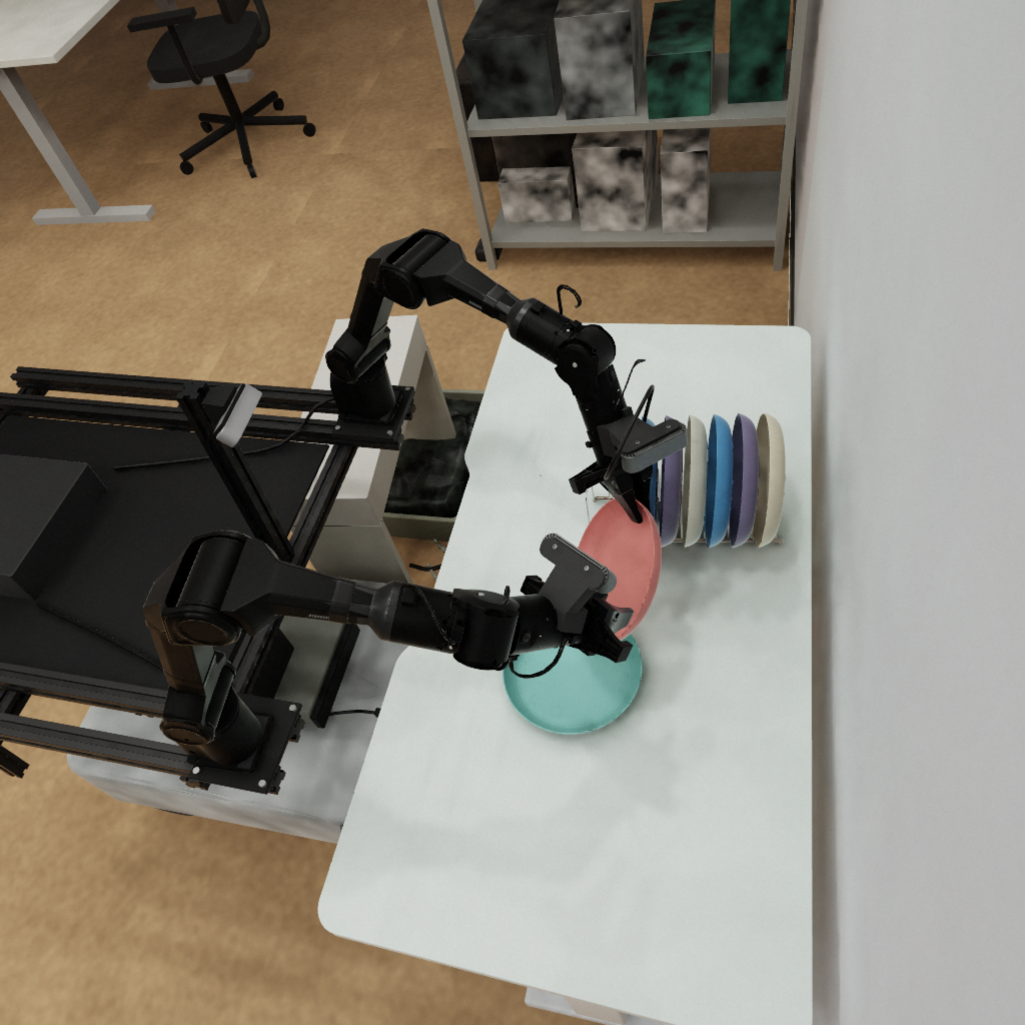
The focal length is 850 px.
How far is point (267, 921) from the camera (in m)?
1.857
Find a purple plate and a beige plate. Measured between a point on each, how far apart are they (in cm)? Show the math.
Purple plate: at (673, 516), depth ≈ 121.5 cm
Beige plate: at (694, 469), depth ≈ 119.0 cm
Difference across the image ≈ 6.9 cm
Depth difference = 121.5 - 119.0 = 2.5 cm
Distance = sqrt(difference across the image^2 + depth difference^2) = sqrt(6.9^2 + 2.5^2) = 7.3 cm
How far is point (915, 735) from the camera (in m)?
0.670
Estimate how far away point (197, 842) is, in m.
1.992
